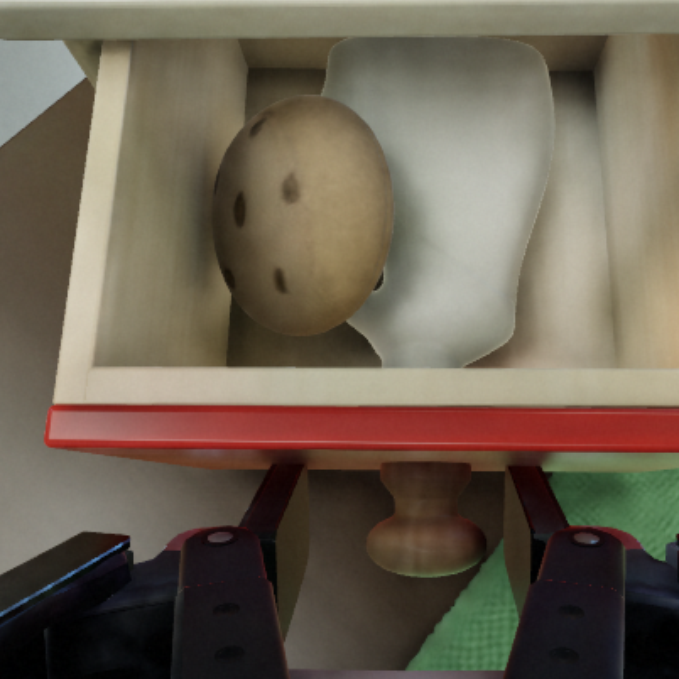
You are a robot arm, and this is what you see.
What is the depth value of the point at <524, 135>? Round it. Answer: Around 18 cm
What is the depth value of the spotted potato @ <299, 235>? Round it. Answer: Around 15 cm
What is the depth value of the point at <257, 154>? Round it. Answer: Around 16 cm
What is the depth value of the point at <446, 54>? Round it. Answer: Around 18 cm
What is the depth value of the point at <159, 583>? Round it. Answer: Around 12 cm
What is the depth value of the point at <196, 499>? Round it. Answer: Around 21 cm
